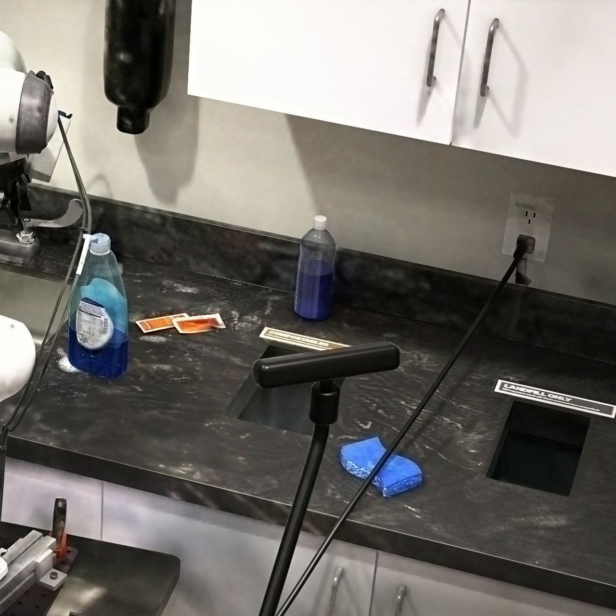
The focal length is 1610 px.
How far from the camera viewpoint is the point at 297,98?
230.1cm

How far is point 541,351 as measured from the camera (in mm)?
2710

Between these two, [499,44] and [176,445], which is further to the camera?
[176,445]

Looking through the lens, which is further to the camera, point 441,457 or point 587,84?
point 441,457

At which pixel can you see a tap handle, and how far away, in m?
(73, 214), 2.832 m

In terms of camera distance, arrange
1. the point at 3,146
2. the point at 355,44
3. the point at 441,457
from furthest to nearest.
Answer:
1. the point at 441,457
2. the point at 355,44
3. the point at 3,146

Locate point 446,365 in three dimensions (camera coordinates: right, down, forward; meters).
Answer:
(0.211, 0.088, 2.443)

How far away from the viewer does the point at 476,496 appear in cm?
232.5

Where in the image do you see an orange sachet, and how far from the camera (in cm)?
(153,324), 266.7 cm

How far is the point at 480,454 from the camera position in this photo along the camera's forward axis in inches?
95.34

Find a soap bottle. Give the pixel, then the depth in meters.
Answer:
(316,266), 2.680 meters

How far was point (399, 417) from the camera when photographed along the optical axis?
98.07 inches

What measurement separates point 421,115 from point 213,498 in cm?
61.9

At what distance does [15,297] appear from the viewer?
2850 millimetres

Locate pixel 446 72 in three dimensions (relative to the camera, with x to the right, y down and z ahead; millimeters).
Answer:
(191, -325, 2218)

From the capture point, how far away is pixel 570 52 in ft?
7.066

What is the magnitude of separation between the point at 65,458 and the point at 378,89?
2.302 feet

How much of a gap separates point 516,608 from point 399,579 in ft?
0.556

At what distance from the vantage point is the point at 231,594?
2384mm

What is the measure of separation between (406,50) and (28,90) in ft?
1.714
